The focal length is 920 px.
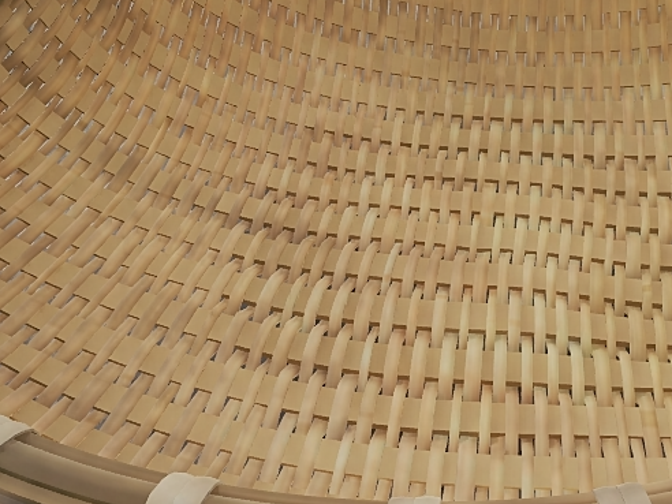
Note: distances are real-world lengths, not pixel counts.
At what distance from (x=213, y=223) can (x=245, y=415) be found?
0.07 meters

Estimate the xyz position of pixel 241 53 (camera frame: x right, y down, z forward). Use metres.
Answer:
(-0.030, -0.063, 0.302)

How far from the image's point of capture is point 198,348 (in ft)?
0.73

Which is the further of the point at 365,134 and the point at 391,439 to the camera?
the point at 365,134

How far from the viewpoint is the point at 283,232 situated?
261mm

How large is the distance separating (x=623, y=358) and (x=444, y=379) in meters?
0.04

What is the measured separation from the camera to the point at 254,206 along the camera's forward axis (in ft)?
0.88

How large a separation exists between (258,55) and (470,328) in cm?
12.6

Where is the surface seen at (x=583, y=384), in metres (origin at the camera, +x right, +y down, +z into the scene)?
(0.059, 0.032, 0.213)

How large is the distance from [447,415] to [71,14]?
159 mm

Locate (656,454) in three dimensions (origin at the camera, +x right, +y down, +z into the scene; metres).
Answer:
(0.071, 0.045, 0.195)

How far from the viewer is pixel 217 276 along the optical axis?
0.24 meters

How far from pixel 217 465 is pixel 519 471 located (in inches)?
2.53

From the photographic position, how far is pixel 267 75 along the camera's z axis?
0.992 feet

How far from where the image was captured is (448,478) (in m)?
0.19

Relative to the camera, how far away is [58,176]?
9.89 inches

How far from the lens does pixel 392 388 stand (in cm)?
21.8

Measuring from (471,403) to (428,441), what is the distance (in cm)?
1.6

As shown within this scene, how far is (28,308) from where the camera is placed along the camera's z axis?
21.4 cm
